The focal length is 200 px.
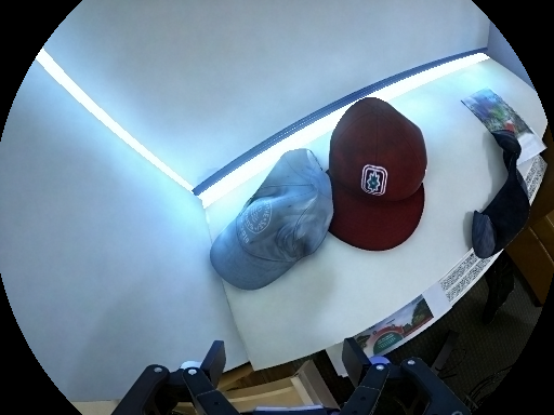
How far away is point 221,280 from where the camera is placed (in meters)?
0.342

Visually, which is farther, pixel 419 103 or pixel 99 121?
pixel 419 103

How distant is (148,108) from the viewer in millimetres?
239

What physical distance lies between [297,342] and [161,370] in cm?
23.7

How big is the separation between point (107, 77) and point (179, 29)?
4.95 inches

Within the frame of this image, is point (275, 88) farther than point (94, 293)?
Yes

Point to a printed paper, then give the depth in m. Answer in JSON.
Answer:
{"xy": [471, 101], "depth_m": 0.277}

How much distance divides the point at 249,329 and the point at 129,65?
454 millimetres

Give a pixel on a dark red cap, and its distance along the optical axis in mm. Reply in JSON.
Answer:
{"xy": [380, 219], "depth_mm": 269}

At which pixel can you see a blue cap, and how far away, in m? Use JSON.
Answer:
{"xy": [280, 209], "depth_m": 0.267}

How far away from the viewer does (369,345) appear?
322 mm

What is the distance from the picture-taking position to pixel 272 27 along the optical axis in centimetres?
21.0

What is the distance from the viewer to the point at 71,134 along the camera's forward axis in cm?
14.5

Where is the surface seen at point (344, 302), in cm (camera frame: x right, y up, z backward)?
(9.8, -13.8, -25.1)

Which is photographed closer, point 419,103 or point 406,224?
point 406,224

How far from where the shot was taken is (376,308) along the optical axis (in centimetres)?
22.9

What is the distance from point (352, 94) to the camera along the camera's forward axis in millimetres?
357

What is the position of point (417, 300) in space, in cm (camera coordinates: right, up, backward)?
(31.1, -20.8, -32.3)

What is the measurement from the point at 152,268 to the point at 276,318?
19.9 cm

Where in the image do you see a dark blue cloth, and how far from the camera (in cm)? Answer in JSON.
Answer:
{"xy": [493, 221], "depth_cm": 16.9}

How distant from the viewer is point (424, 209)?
0.256 m
